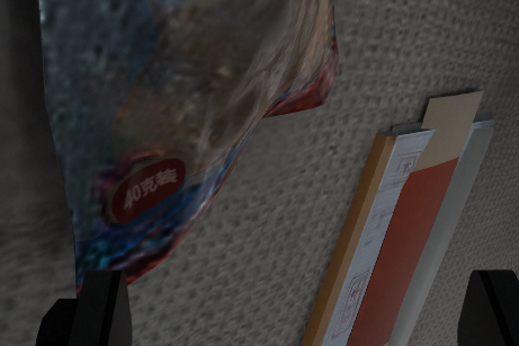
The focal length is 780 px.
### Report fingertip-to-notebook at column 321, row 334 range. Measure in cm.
25.8 centimeters

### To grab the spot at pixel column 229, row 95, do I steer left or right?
Left

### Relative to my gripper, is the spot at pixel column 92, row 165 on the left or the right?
Left

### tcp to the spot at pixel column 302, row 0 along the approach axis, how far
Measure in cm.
8.0 centimeters

